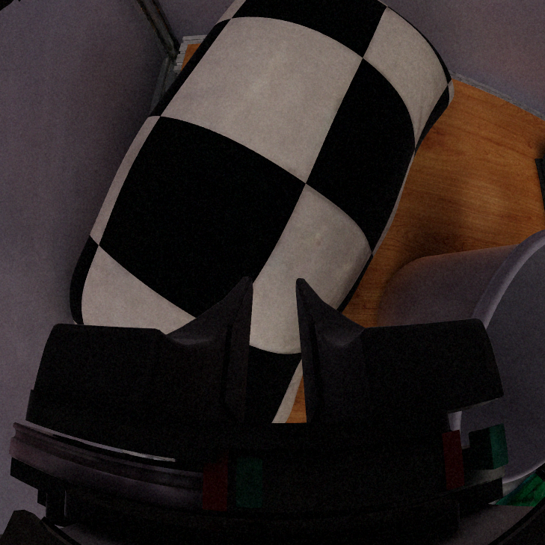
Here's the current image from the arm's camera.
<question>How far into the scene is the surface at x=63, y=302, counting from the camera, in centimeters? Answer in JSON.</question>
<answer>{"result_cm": 31.7}</answer>
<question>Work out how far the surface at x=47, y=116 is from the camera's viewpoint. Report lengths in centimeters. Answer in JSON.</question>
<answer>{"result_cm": 23.1}</answer>
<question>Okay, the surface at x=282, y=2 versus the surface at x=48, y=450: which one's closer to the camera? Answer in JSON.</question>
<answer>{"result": "surface at x=48, y=450"}</answer>
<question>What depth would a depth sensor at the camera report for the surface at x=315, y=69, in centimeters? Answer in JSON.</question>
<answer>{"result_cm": 21.9}</answer>
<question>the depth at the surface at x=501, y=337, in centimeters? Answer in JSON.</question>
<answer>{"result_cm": 35.3}</answer>
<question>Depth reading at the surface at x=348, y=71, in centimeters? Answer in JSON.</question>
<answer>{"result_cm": 22.4}</answer>
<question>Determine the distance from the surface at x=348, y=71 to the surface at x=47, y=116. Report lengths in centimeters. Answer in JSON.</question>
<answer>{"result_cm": 32.4}</answer>
